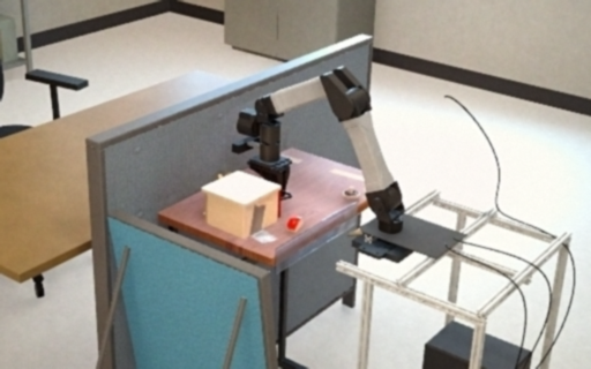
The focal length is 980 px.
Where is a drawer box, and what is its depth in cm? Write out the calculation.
Location: (232, 218)
Opposite edges: (205, 192), (277, 216)
Size in pixels = √((277 - 205)² + (216 - 192)²) = 76 px
True size ≈ 20.3 cm
Distance from the camera = focal length · true size / size in pixels = 980 · 20.3 / 76 = 261.8 cm
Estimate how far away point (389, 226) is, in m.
2.49
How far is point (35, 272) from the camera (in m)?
2.49
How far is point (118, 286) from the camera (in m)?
2.49
